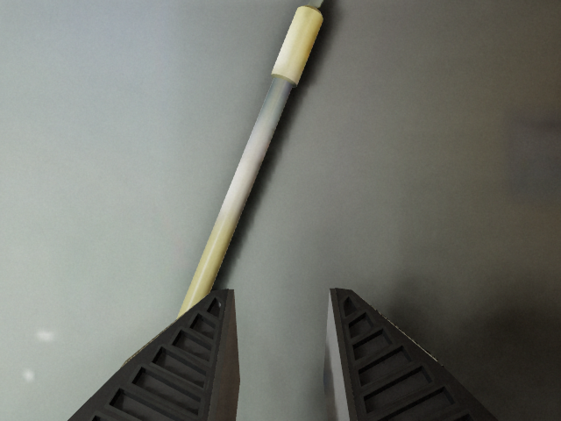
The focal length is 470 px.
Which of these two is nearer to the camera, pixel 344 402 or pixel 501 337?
pixel 344 402

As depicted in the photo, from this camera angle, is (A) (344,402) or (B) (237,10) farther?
(B) (237,10)

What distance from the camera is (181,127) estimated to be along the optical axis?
0.449ft

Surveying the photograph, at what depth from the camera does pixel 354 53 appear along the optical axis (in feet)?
0.455

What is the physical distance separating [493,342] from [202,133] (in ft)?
0.335

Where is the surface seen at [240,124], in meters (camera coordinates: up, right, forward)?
(0.025, -0.012, 0.137)

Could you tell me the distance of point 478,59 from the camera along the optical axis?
13.9 cm

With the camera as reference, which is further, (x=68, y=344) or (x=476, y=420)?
(x=68, y=344)

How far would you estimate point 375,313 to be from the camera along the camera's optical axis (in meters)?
0.087

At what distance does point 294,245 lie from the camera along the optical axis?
0.443 ft

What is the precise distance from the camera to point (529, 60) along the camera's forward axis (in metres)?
0.139

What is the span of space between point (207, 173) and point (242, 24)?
1.79 inches

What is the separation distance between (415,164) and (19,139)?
115 millimetres

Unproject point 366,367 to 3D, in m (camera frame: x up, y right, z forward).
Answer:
(-0.026, 0.014, 0.077)

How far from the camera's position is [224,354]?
0.079 meters

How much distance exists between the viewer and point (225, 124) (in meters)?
0.137

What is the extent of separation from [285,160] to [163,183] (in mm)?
36
